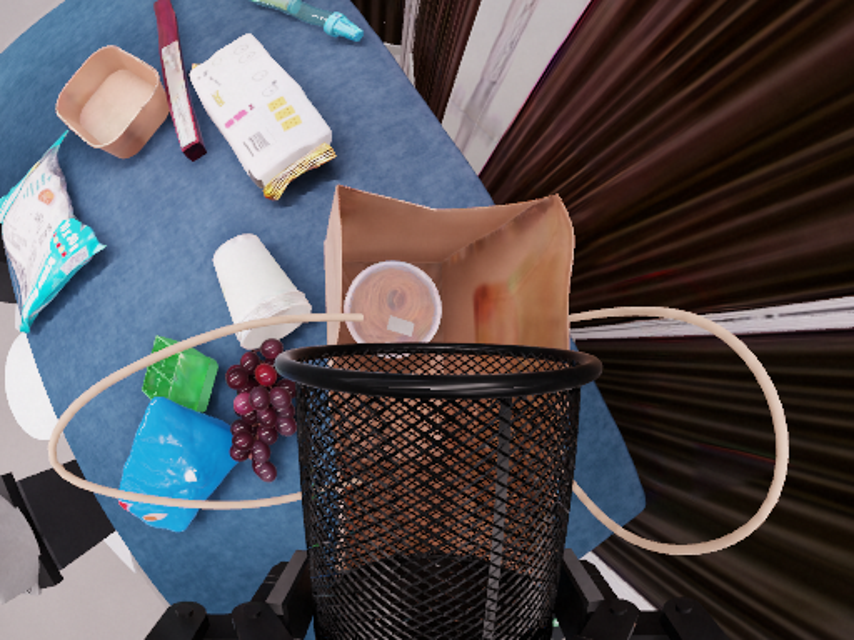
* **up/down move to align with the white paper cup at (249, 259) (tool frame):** 15 centimetres up.
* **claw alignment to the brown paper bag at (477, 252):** 4 centimetres right, 15 centimetres up.
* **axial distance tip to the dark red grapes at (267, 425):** 24 centimetres.
